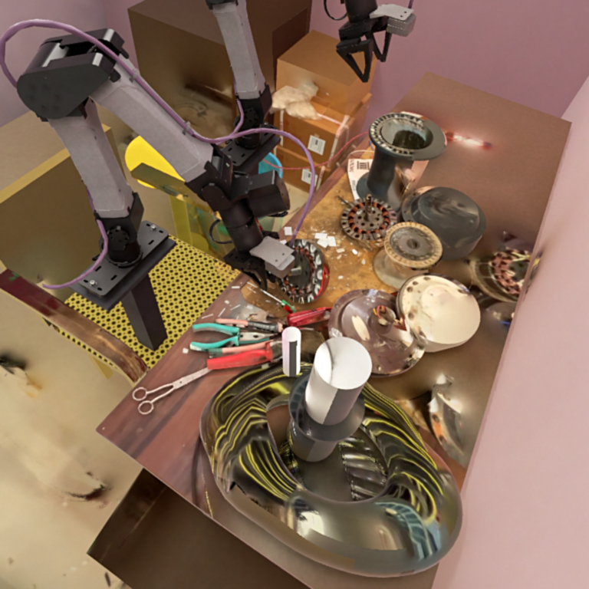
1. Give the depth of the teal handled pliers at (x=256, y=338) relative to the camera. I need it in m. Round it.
0.83
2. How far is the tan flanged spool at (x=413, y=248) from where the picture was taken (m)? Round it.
0.90
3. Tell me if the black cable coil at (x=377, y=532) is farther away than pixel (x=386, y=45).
no
